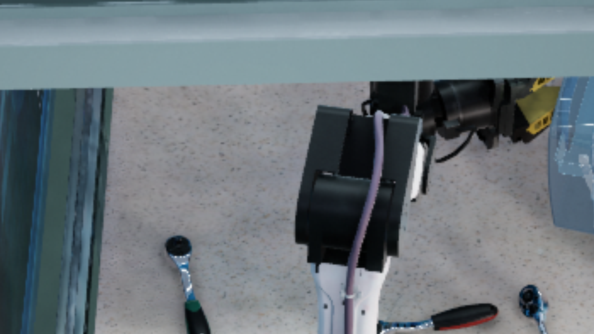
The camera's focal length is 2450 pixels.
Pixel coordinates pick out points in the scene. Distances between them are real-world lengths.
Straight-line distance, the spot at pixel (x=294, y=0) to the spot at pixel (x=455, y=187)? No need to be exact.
4ft.
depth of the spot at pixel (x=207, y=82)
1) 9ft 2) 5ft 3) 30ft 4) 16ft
2)
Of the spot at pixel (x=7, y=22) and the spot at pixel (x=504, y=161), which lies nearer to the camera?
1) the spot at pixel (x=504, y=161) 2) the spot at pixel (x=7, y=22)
2)
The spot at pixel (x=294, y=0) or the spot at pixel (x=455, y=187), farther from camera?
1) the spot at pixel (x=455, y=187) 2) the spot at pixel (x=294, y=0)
1)
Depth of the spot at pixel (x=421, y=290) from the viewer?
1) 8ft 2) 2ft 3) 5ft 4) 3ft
1)
